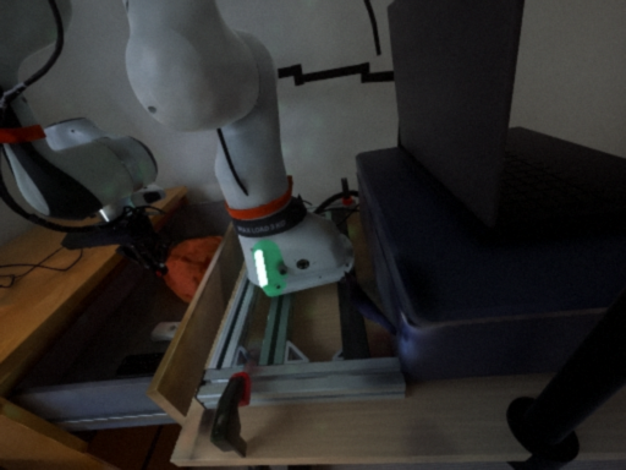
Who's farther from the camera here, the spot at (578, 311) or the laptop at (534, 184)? The laptop at (534, 184).
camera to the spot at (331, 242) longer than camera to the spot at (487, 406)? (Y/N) Y.
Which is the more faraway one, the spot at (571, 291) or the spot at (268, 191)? The spot at (268, 191).
